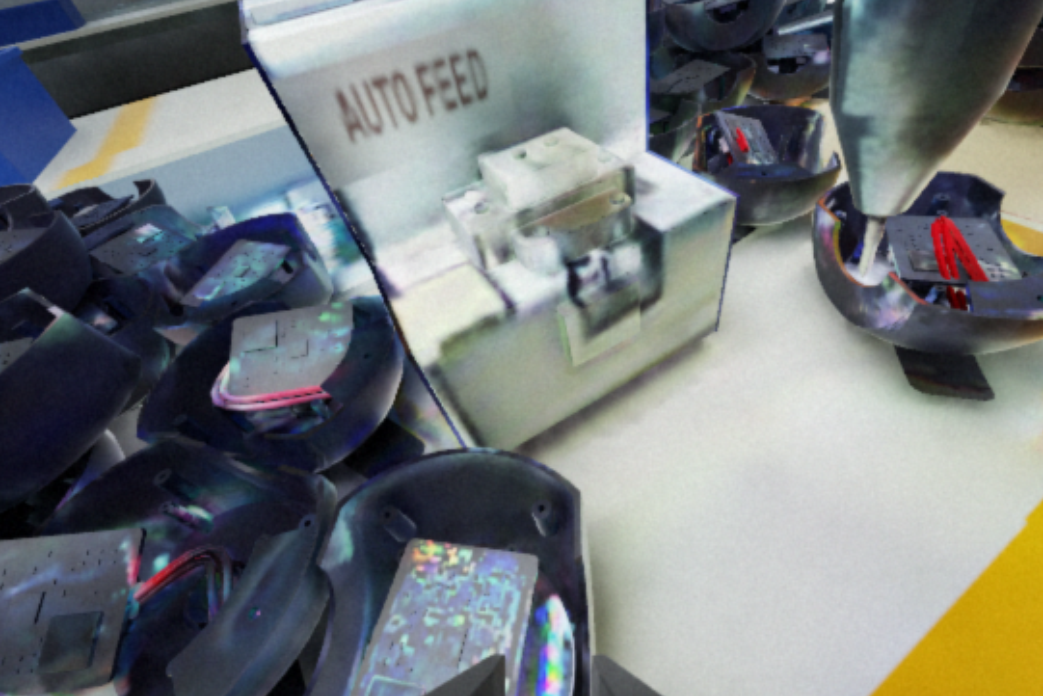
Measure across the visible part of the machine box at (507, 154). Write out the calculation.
True size: about 12.4 cm
Endpoints: (352, 237), (649, 80)
Apparent size = sqrt((649 - 352)^2 + (237 - 80)^2) = 336 px
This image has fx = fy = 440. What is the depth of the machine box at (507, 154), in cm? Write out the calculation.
Distance = focal length * true size / apparent size = 440 * 12.4 / 336 = 16.2 cm
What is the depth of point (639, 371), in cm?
18.8
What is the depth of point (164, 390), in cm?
18.6
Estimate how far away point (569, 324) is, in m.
0.138
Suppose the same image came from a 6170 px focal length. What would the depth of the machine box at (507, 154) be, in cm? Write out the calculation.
Distance = focal length * true size / apparent size = 6170 * 12.4 / 336 = 227.7 cm
